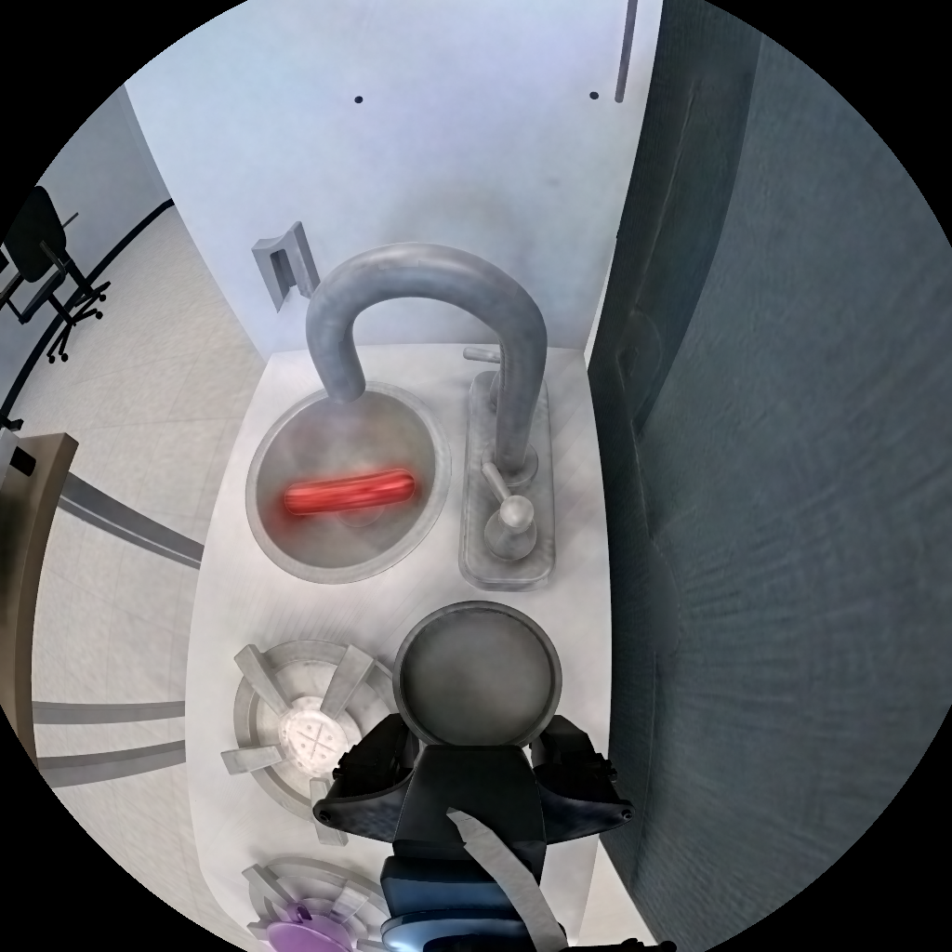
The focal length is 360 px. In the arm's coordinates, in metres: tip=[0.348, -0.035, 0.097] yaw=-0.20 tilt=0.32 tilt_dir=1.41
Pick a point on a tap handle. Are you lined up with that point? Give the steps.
Tap handle: at (513, 530)
Where the gripper would land: (475, 710)
Gap right in the image: about 0.018 m
Gap up in the image: about 0.096 m
Image right, in the arm's axes = (cos(yaw), sin(yaw)) = (cos(-0.20), sin(-0.20)) = (0.980, -0.199)
Image up, in the arm's axes = (-sin(yaw), cos(yaw)) = (0.199, 0.980)
Move = gap right * image right + gap up * image up = 0.018 * (0.980, -0.199) + 0.096 * (0.199, 0.980) = (0.037, 0.090) m
New position = tip + move = (0.348, -0.035) + (0.037, 0.090) = (0.385, 0.055) m
Distance to move = sqrt(0.037^2 + 0.090^2) = 0.097 m
Lined up (within 0.02 m)? 0.097 >= 0.02, so no
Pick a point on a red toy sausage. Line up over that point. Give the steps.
Red toy sausage: at (370, 496)
Where the gripper would land: (475, 710)
Gap right in the image: about -0.078 m
Gap up in the image: about 0.141 m
Image right, in the arm's axes = (cos(yaw), sin(yaw)) = (cos(-0.20), sin(-0.20)) = (0.980, -0.199)
Image up, in the arm's axes = (-sin(yaw), cos(yaw)) = (0.199, 0.980)
Move = gap right * image right + gap up * image up = -0.078 * (0.980, -0.199) + 0.141 * (0.199, 0.980) = (-0.048, 0.154) m
New position = tip + move = (0.348, -0.035) + (-0.048, 0.154) = (0.300, 0.119) m
Distance to move = sqrt((-0.048)^2 + 0.154^2) = 0.161 m
Lined up already (within 0.02 m)? 0.161 >= 0.02, so no
